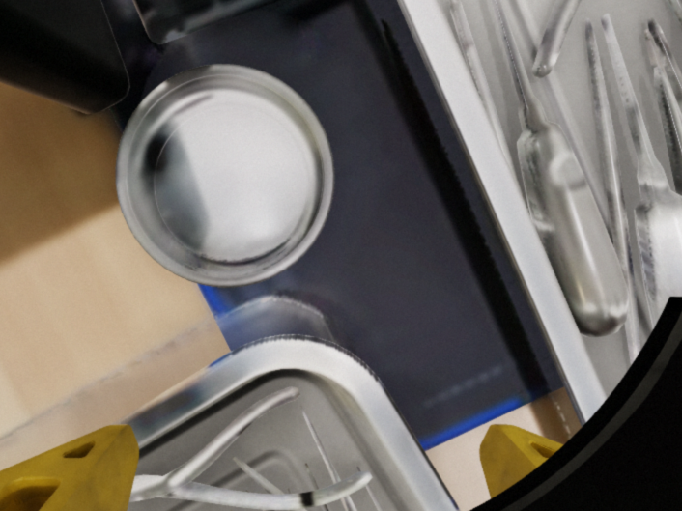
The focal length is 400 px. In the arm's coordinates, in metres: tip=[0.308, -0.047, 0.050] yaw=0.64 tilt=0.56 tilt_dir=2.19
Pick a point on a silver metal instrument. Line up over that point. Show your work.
Silver metal instrument: pixel (151, 487)
Spot straight below the gripper: (300, 371)
Offset right in the picture: about -0.064 m
Offset up in the picture: about -0.048 m
Picture right, in the arm's axes = (cos(yaw), sin(yaw)) = (cos(0.64), sin(0.64)) = (0.802, 0.597)
Picture up, in the arm's axes = (-sin(yaw), cos(yaw)) = (-0.597, 0.802)
Move = offset right * picture right + offset up * picture up = -0.064 * (0.802, 0.597) + (-0.048) * (-0.597, 0.802) = (-0.023, -0.077) m
Goal = tip + move = (0.308, -0.047) + (-0.023, -0.077) = (0.285, -0.124) m
Length of the move = sqrt((-0.023)^2 + (-0.077)^2) = 0.080 m
Lined up before the move (within 0.02 m)? 0.080 >= 0.02, so no
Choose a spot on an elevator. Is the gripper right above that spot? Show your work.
Elevator: pixel (540, 148)
Spot straight below the gripper: (300, 371)
Offset right in the picture: about 0.092 m
Offset up in the picture: about 0.091 m
Picture right, in the arm's axes = (cos(yaw), sin(yaw)) = (cos(0.64), sin(0.64)) = (0.802, 0.597)
Picture up, in the arm's axes = (-sin(yaw), cos(yaw)) = (-0.597, 0.802)
Move = offset right * picture right + offset up * picture up = 0.092 * (0.802, 0.597) + 0.091 * (-0.597, 0.802) = (0.019, 0.128) m
Goal = tip + move = (0.308, -0.047) + (0.019, 0.128) = (0.327, 0.081) m
Length of the move = sqrt(0.019^2 + 0.128^2) = 0.129 m
Lined up (within 0.02 m)? 0.129 >= 0.02, so no
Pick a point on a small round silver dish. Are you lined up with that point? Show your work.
Small round silver dish: pixel (244, 158)
Spot straight below the gripper: (300, 371)
Offset right in the picture: about -0.023 m
Offset up in the picture: about 0.091 m
Picture right, in the arm's axes = (cos(yaw), sin(yaw)) = (cos(0.64), sin(0.64)) = (0.802, 0.597)
Picture up, in the arm's axes = (-sin(yaw), cos(yaw)) = (-0.597, 0.802)
Move = offset right * picture right + offset up * picture up = -0.023 * (0.802, 0.597) + 0.091 * (-0.597, 0.802) = (-0.073, 0.059) m
Goal = tip + move = (0.308, -0.047) + (-0.073, 0.059) = (0.235, 0.012) m
Length of the move = sqrt((-0.073)^2 + 0.059^2) = 0.094 m
Lined up (within 0.02 m)? 0.094 >= 0.02, so no
